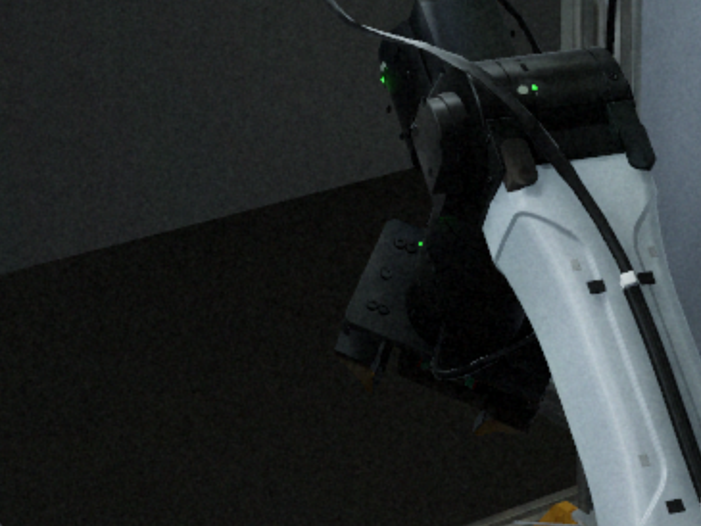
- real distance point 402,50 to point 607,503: 26 centimetres.
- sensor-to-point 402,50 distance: 101 centimetres.
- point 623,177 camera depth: 89 centimetres.
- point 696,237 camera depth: 120 centimetres.
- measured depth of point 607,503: 85 centimetres.
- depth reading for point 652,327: 85 centimetres.
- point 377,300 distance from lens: 106 centimetres.
